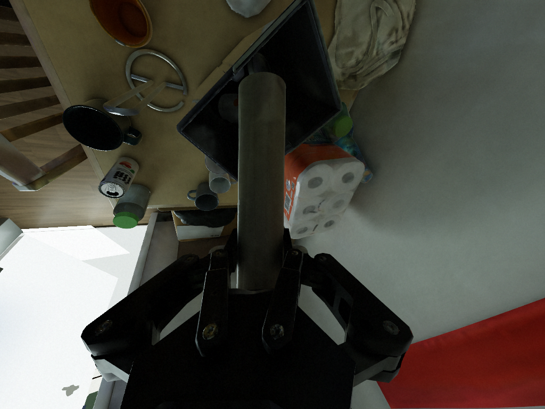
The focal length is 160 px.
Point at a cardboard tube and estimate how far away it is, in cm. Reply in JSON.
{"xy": [256, 177], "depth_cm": 13.8}
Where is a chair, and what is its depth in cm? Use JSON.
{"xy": [13, 169], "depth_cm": 39.5}
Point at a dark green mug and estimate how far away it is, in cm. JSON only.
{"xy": [108, 127], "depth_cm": 46.5}
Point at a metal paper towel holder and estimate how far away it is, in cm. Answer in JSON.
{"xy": [117, 101], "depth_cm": 24.8}
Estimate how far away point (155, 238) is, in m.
1.39
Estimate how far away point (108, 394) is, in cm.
74.9
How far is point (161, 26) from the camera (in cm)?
38.1
